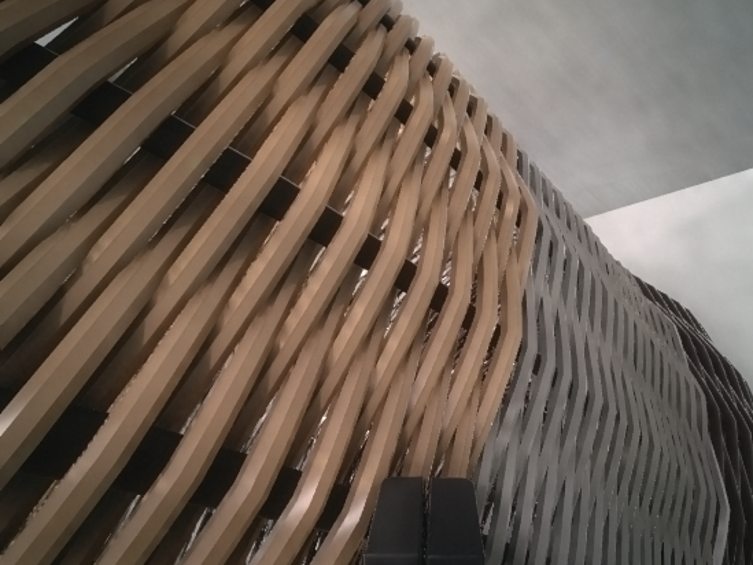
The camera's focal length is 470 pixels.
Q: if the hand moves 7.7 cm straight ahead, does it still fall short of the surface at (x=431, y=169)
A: no
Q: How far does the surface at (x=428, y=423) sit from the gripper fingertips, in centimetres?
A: about 1.6 cm
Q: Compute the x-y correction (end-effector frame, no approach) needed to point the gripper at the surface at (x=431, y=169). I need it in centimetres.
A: right by 0.0 cm; up by 6.3 cm
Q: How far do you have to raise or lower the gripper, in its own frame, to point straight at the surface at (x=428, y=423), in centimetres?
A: up by 1.3 cm
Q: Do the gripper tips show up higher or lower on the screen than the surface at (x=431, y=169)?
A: lower
